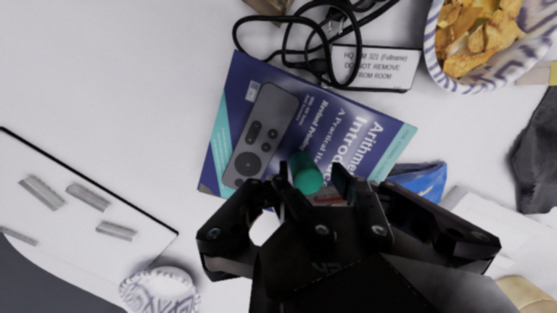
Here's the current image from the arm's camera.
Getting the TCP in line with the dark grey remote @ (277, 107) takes 0.033 m left and 0.060 m up.
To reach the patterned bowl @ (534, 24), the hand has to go right.
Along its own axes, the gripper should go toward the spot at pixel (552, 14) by 0.264 m right and 0.155 m up.
